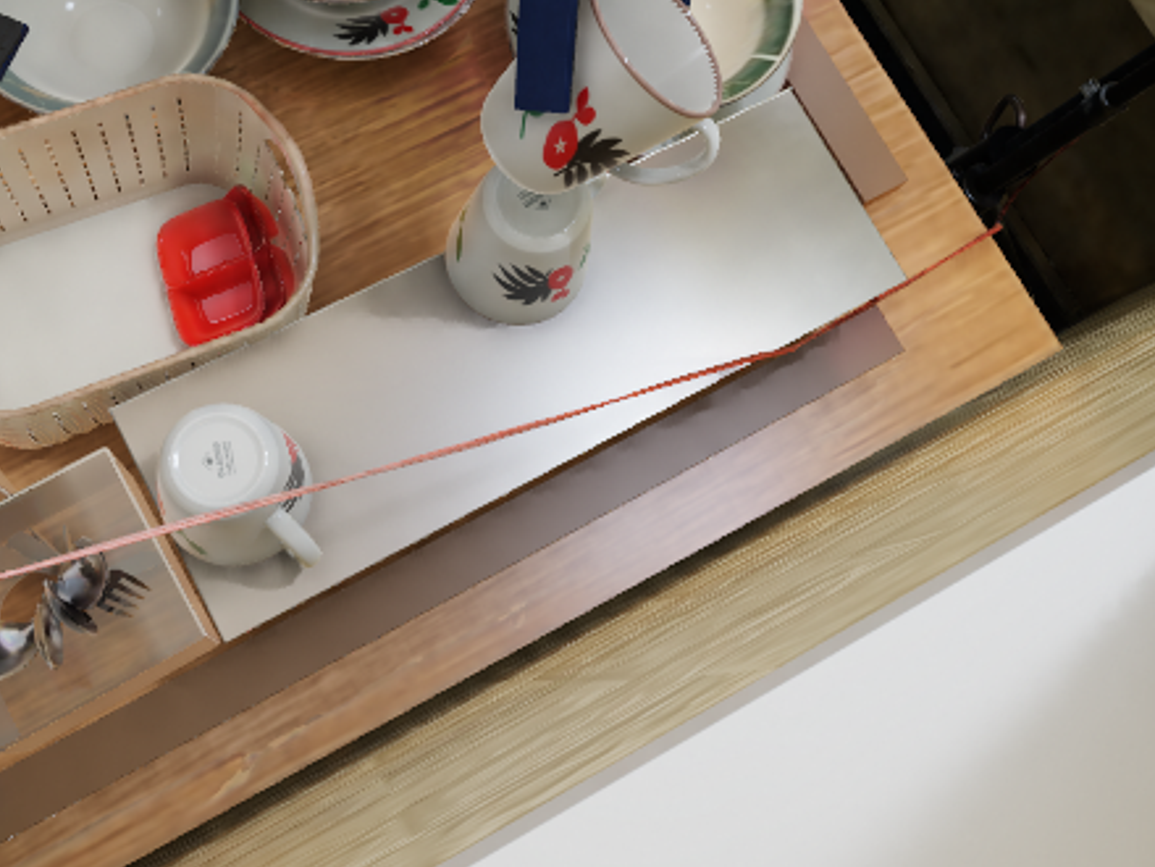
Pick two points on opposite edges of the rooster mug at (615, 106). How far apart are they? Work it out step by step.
Physical span ≈ 10.6 cm
Edge pixels: (545, 193), (692, 13)
Span in pixels = √((692 - 545)² + (193 - 13)²) = 232 px
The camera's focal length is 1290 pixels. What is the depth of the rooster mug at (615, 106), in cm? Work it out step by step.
Depth = focal length · physical span / span in pixels = 1290 · 10.6 / 232 = 58.9 cm
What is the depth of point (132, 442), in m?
0.704
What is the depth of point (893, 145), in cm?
89.3
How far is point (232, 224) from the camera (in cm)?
80.7
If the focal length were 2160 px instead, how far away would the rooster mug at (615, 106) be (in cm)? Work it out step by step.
Depth = focal length · physical span / span in pixels = 2160 · 10.6 / 232 = 98.7 cm
